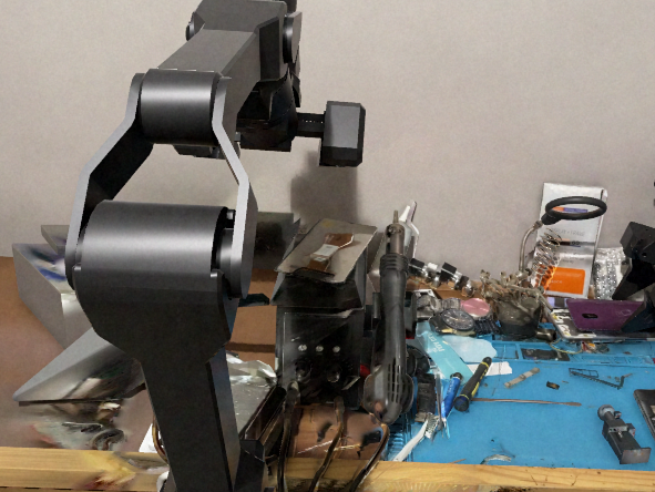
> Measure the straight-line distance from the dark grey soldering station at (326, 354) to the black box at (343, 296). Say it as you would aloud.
Eight centimetres.
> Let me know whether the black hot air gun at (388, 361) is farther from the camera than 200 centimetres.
No.
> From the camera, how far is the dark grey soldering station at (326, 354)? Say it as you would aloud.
Eighty-two centimetres.
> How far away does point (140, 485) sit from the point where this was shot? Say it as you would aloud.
Seventy-three centimetres.
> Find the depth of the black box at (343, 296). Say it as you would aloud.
Seventy-seven centimetres.
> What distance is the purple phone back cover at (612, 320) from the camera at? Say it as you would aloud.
Ninety-eight centimetres.
